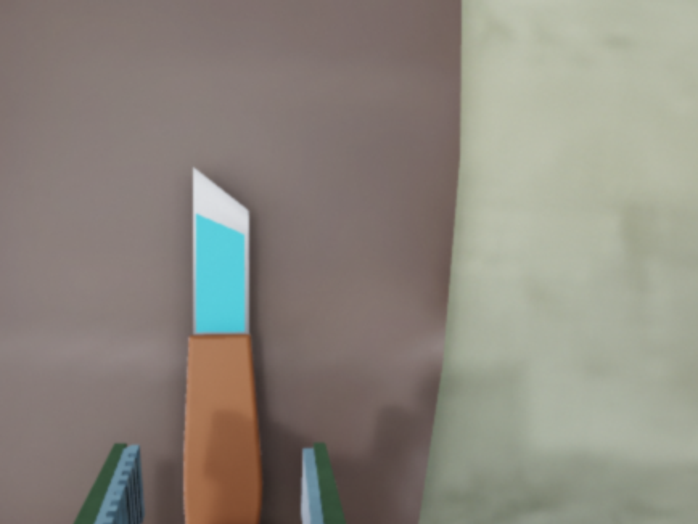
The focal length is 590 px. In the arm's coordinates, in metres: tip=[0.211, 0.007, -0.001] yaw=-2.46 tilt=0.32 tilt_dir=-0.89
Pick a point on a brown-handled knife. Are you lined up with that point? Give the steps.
Brown-handled knife: pixel (230, 483)
Where the gripper would land: (229, 441)
Error right in the image: about 0.001 m
Error up in the image: about -0.015 m
Image right, in the arm's axes = (cos(yaw), sin(yaw)) = (cos(-2.46), sin(-2.46)) = (-0.777, -0.630)
Image up, in the arm's axes = (-sin(yaw), cos(yaw)) = (0.630, -0.777)
Move = error right * image right + error up * image up = 0.001 * (-0.777, -0.630) + (-0.015) * (0.630, -0.777) = (-0.010, 0.011) m
New position = tip + move = (0.211, 0.007) + (-0.010, 0.011) = (0.201, 0.018) m
Distance to move = sqrt((-0.010)^2 + 0.011^2) = 0.015 m
Lined up (within 0.02 m)? 0.015 < 0.02, so yes
